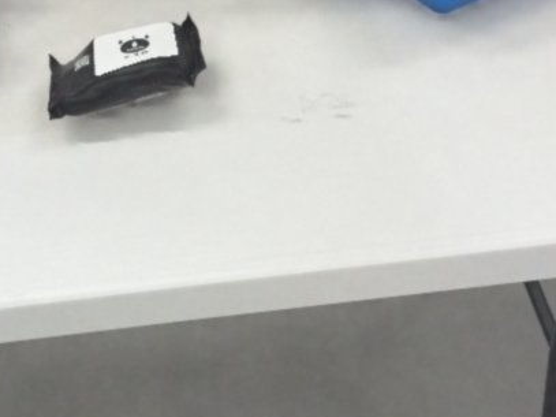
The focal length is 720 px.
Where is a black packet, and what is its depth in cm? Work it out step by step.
Position in the image: (130, 52)
Opposite edges: (49, 86), (200, 46)
Span in pixels = sqrt((200 - 49)**2 + (86 - 46)**2) = 156 px
True span ~ 12.3 cm
Depth = focal length * true span / span in pixels = 720 * 12.3 / 156 = 56.8 cm
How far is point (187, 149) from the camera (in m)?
0.536
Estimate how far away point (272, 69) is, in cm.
60.0
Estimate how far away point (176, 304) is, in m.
0.454
